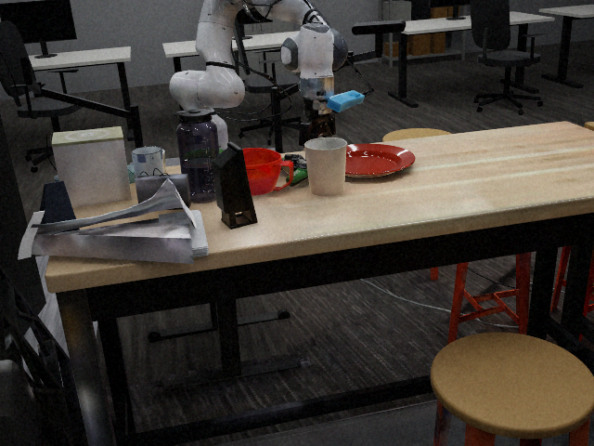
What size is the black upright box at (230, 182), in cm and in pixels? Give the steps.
Real size: about 16.2 cm
Edges: (224, 150), (240, 227)
Size in pixels = sqrt((240 - 224)^2 + (227 - 150)^2) = 79 px
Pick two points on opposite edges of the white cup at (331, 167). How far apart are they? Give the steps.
Real size: about 8.6 cm
Edges: (307, 167), (345, 167)
Size in pixels = 345 - 307 = 38 px
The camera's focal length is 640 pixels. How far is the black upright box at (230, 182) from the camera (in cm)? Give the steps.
Depth = focal length * real size / size in pixels = 640 * 16.2 / 79 = 131.2 cm
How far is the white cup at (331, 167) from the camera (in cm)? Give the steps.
Depth = focal length * real size / size in pixels = 640 * 8.6 / 38 = 144.8 cm
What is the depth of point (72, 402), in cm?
174.2
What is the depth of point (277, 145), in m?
2.47
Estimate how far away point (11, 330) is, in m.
1.57
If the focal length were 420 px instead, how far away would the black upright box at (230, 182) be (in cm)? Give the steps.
Depth = focal length * real size / size in pixels = 420 * 16.2 / 79 = 86.1 cm
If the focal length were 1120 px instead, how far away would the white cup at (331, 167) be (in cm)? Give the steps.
Depth = focal length * real size / size in pixels = 1120 * 8.6 / 38 = 253.5 cm
